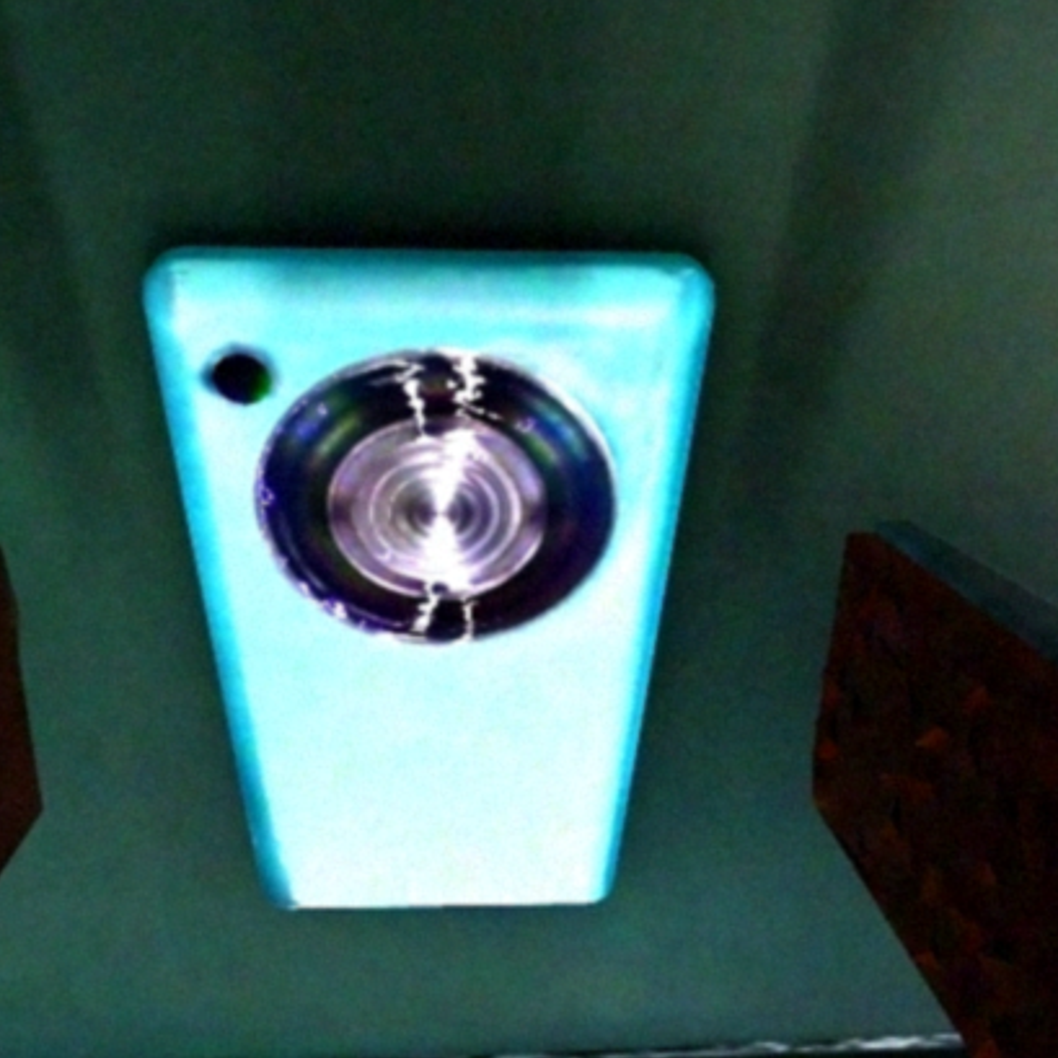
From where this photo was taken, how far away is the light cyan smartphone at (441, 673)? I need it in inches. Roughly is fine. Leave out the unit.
5

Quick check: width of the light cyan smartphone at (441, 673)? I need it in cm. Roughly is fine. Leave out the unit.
5

